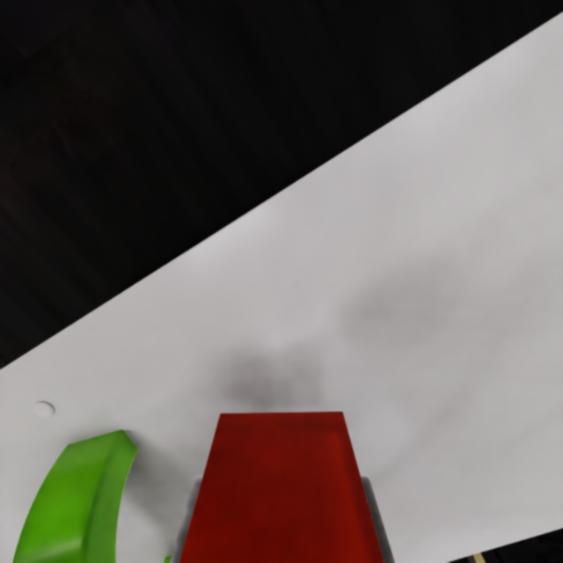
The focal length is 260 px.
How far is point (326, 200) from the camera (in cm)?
11.1
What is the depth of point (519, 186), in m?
0.108
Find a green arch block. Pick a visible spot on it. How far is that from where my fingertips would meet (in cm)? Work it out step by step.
Where the fingertips would meet: pixel (282, 486), depth ≈ 9.9 cm
Green arch block: pixel (75, 524), depth ≈ 12.3 cm
Forward = object depth − fingertip depth = 12.3 − 9.9 = 2.4 cm
Right of the fingertips ≈ -9.8 cm
Down from the fingertips ≈ 3.7 cm
Straight-line distance = √(forward² + right² + down²) = √(2.4² + (-9.8)² + 3.7²) = 10.7 cm
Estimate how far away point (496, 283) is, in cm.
12.3
